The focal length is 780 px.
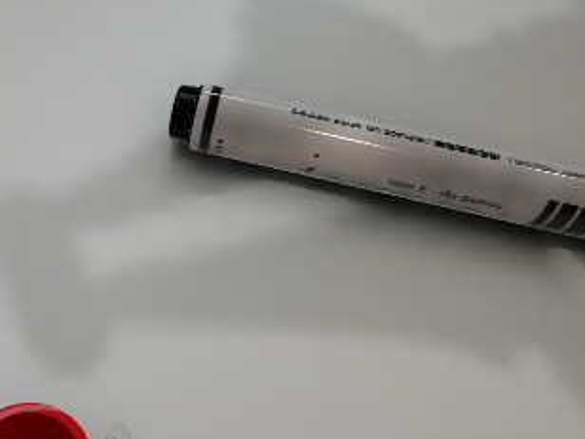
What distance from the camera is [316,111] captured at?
0.574ft

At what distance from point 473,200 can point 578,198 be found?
0.83 inches

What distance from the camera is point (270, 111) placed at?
0.562 ft

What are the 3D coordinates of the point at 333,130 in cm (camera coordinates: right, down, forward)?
(0.9, -2.0, 17.2)

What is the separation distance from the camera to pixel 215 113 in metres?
0.169

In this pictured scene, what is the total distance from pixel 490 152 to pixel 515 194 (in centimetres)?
1.0

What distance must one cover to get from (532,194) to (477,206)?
1.1 cm

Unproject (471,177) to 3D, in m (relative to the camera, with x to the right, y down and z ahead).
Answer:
(0.038, -0.009, 0.174)

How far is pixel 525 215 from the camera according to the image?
0.178 metres

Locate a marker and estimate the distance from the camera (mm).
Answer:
(551, 206), 176 mm

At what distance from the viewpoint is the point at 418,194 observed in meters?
0.177

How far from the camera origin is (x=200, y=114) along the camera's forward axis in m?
0.169

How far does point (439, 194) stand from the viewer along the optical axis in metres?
0.176

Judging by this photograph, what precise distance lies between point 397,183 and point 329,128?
0.019m

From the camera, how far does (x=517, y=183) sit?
0.175m
